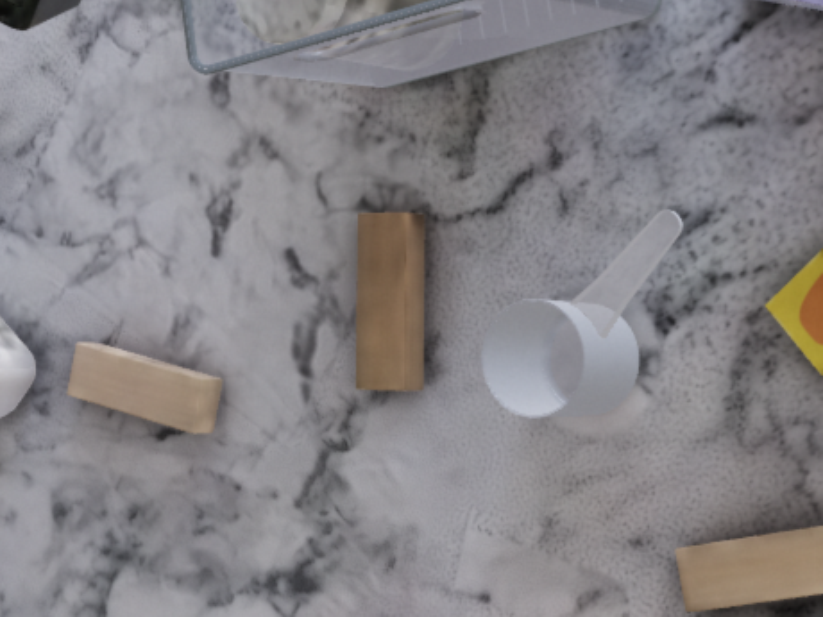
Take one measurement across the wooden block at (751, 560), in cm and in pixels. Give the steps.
True size ~ 2.5 cm
Opposite edges: (748, 536), (757, 602)
Size in the image = sqrt((757 - 748)**2 + (602 - 536)**2) = 67 px
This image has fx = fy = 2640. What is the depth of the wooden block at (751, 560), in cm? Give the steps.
Depth = focal length * true size / size in the image = 2640 * 2.5 / 67 = 98.5 cm
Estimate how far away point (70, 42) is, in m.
1.25
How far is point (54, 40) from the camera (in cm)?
125.9
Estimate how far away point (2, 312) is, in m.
1.26
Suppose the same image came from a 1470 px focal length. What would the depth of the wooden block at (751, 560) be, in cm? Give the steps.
Depth = focal length * true size / size in the image = 1470 * 2.5 / 67 = 54.9 cm
